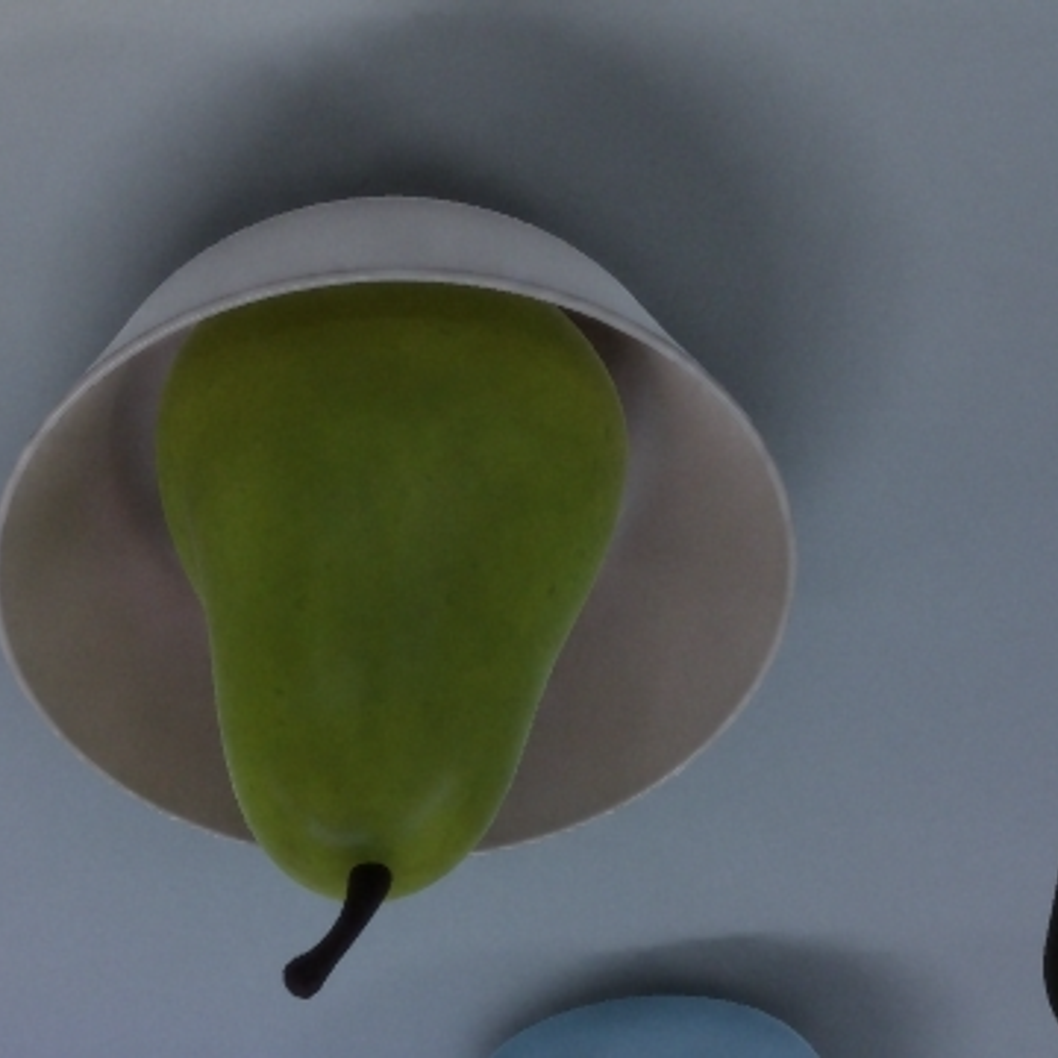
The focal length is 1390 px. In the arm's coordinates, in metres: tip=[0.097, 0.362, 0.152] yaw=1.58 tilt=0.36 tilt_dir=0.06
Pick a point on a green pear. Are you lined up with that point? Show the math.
Green pear: at (304, 471)
Where the gripper would land: (415, 279)
Gap right in the image ≈ -0.014 m
Gap up in the image ≈ -0.020 m
Image right, in the arm's axes = (cos(yaw), sin(yaw)) = (cos(1.58), sin(1.58)) = (-0.009, 1.000)
Image up, in the arm's axes = (-sin(yaw), cos(yaw)) = (-1.000, -0.009)
Move = gap right × image right + gap up × image up = -0.014 × (-0.009, 1.000) + (-0.020) × (-1.000, -0.009) = (0.020, -0.014) m
New position = tip + move = (0.097, 0.362) + (0.020, -0.014) = (0.117, 0.348) m
Distance to move = √(0.020² + (-0.014)²) = 0.024 m
Lined up (within 0.02 m)? 0.024 ≥ 0.02, so no
